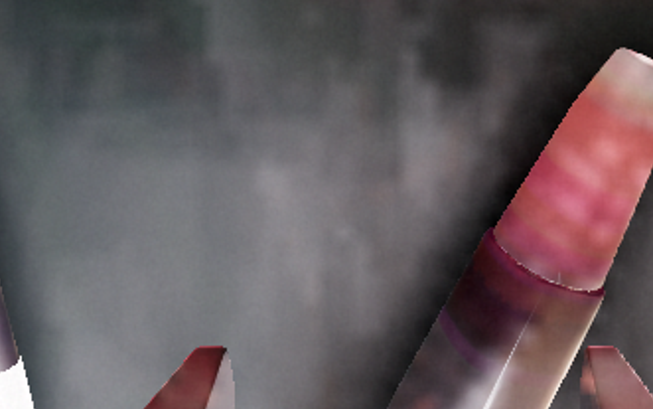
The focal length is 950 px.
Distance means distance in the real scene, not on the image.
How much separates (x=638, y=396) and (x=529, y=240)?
0.108 feet

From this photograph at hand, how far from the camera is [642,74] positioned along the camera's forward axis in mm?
133

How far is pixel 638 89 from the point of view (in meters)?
0.133

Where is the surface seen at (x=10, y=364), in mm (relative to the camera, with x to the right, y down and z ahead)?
(-54, 27, 176)

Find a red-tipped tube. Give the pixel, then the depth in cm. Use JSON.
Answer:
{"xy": [498, 321], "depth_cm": 14.4}

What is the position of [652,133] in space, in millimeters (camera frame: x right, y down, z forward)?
(48, -10, 135)

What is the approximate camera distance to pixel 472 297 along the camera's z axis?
149mm

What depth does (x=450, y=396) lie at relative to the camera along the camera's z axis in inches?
5.88

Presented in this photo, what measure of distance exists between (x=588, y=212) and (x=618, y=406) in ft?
0.110

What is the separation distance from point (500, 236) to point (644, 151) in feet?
0.084

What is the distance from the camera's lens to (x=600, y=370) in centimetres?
12.0

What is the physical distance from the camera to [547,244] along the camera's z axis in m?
0.140

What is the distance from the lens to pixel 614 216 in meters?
0.138

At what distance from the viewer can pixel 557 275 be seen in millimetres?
141
